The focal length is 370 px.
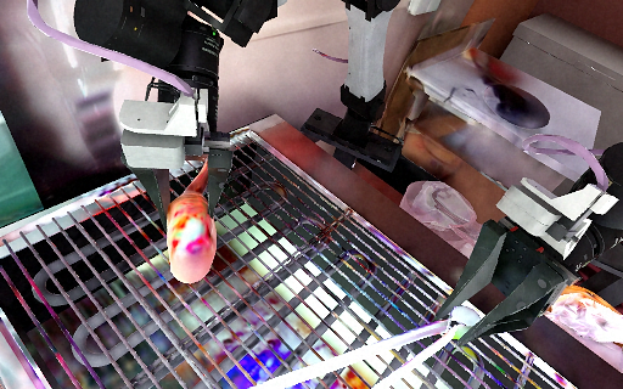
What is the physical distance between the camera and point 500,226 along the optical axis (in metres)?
0.351

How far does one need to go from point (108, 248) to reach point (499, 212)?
1.363m

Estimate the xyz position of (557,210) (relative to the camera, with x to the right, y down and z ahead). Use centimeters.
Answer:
(20.3, 1.4, 30.4)

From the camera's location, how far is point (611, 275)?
81.1 centimetres

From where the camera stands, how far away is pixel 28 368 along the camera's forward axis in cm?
33.1

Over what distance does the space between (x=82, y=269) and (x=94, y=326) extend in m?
0.155

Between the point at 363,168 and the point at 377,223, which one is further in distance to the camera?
the point at 363,168

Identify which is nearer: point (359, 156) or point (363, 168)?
point (359, 156)

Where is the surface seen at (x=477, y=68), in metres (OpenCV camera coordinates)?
(0.771, -0.584, 1.709)

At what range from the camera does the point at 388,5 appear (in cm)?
50.8

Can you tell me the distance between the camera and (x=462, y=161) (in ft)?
5.042

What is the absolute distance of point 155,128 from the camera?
0.264 meters

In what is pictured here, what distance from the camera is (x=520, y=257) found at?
350 millimetres

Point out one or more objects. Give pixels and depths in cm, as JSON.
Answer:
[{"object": "grill rack", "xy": [102, 193], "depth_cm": 47.9}, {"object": "orange basket", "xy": [579, 289], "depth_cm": 69.4}, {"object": "plump tapered food", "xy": [192, 261], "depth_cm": 36.4}]

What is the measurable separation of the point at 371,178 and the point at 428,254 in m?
0.411

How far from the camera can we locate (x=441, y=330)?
1.291ft

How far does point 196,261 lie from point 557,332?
0.484 meters

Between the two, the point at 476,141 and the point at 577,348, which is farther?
the point at 476,141
